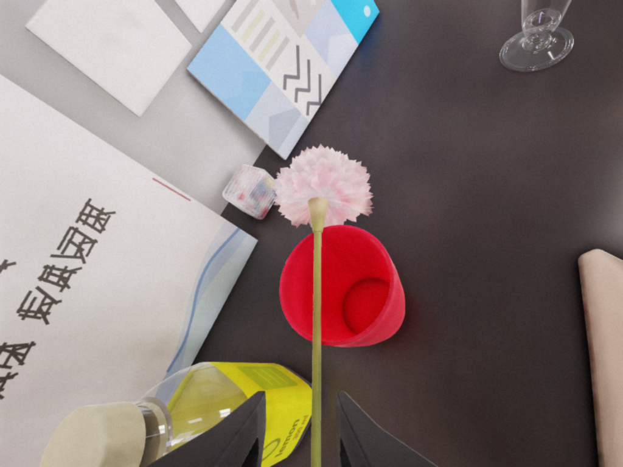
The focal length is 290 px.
Prompt: How far should the end effector advance along its axis to be level with the blue patterned panel at (x=291, y=53) in millimetres?
Response: Approx. 263 millimeters

Prompt: Sideways move to line up with the point at (x=235, y=163), please. In millimetres, please.
Response: Left: 92 millimeters

Prompt: If the hand keeps moving straight where it points, how far until the fingertips are level with the small whitish cube at (x=257, y=190) in millimetres?
Response: Approx. 221 millimeters

Prompt: You're trying to reach the pink flower at (x=322, y=198). Move left or right?
Response: Right

Prompt: How far do the arm's fingertips sit from the clear tall glass at (x=522, y=48) in millimetres?
Response: Approx. 350 millimeters

